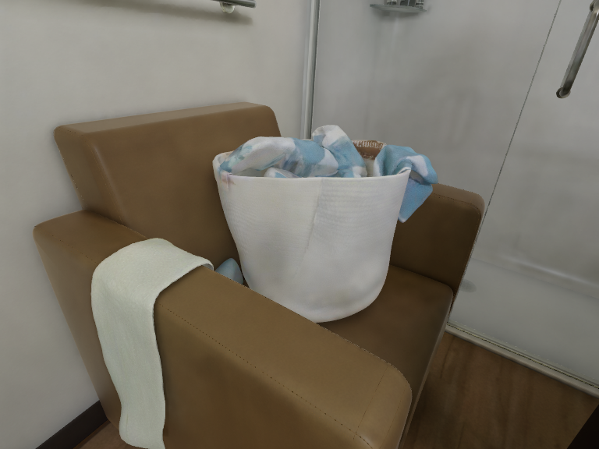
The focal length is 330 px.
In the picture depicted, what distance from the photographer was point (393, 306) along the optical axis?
794 millimetres

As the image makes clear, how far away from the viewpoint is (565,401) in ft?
3.620

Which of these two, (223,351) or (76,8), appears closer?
(223,351)

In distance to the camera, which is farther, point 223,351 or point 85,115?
point 85,115

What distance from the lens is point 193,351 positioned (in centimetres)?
41.2

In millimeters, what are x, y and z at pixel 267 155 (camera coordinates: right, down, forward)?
(-62, -133, 626)

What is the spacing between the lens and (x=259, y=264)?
0.682 metres

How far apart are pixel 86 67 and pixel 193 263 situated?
0.493 metres

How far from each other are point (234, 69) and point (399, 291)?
80.3cm

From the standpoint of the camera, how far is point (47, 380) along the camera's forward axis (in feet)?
2.578

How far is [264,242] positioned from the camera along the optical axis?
0.637 m

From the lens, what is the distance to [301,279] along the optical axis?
65.5cm

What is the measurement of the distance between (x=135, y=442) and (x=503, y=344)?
131.0 cm

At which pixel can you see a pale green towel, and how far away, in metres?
[121, 315], 0.472 metres

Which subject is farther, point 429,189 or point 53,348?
point 53,348

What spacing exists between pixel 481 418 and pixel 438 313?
0.521 meters

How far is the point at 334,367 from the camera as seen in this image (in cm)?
35.8

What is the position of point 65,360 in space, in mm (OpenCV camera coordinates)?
(-580, 338, 809)
